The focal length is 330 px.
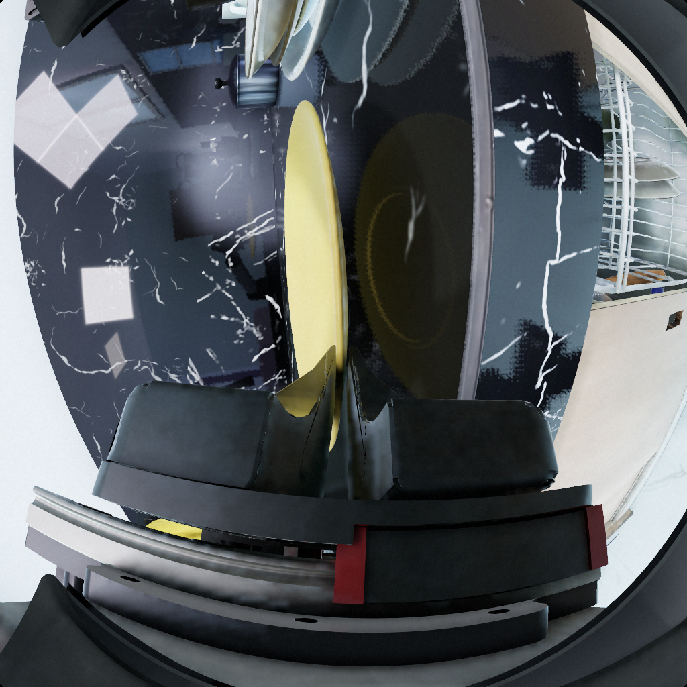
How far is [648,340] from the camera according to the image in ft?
0.843

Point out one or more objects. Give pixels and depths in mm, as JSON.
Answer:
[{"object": "big yellow plate", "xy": [323, 280], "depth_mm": 198}, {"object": "white wire dish rack", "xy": [619, 266], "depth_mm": 221}]

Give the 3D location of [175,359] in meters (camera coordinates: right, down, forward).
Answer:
(-0.379, 0.037, 0.687)

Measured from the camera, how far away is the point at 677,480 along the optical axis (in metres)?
0.503

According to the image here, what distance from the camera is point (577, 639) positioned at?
0.008 metres

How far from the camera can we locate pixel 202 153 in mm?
547

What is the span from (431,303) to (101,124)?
74.3 cm

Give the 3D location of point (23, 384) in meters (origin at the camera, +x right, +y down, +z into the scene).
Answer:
(-0.823, 0.104, 0.570)

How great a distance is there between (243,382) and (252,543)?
726mm

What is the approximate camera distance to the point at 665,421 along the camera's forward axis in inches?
17.24

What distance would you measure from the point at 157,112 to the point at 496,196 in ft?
2.285

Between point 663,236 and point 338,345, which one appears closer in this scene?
point 338,345

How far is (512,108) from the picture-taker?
9.7 cm

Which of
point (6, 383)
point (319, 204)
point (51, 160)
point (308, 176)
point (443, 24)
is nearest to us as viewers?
point (443, 24)

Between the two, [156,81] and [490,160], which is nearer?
[490,160]

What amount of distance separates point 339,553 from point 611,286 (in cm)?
32.9

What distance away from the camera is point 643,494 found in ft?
1.989

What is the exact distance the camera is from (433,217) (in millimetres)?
135
